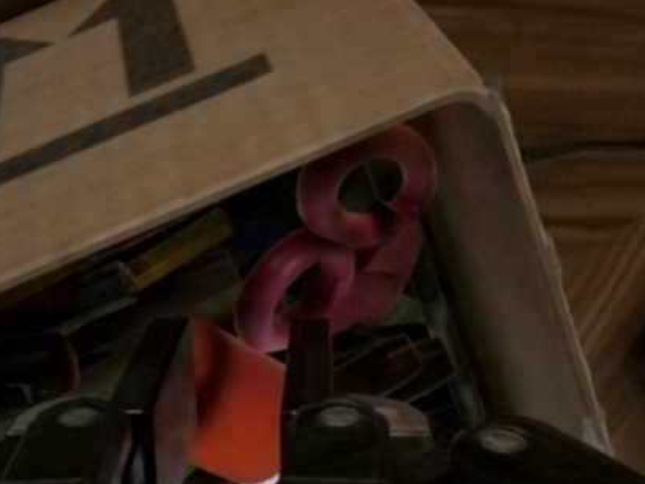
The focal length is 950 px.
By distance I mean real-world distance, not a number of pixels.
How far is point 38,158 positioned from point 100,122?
11mm

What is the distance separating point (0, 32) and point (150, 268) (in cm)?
6.1

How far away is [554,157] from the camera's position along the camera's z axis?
24.6 cm

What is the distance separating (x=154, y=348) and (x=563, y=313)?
62 millimetres

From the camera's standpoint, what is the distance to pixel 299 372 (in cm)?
13.2

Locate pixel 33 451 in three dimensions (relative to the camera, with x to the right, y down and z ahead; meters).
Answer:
(-0.032, 0.023, 0.104)

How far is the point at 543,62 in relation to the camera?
0.249 metres

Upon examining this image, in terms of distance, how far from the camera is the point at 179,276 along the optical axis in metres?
0.205

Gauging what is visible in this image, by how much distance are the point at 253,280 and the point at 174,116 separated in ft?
0.105

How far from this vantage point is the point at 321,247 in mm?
162

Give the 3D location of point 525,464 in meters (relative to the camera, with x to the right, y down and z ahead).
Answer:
(0.022, 0.024, 0.102)

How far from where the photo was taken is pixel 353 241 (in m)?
0.172

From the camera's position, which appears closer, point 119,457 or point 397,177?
point 119,457

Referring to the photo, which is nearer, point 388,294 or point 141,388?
point 141,388

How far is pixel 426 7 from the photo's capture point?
232 millimetres

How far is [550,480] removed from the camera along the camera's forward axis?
0.323 feet

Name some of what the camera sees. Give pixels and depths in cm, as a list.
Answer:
- pink scissors [372, 260]: 18.7 cm

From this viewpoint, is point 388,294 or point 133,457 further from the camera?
point 388,294
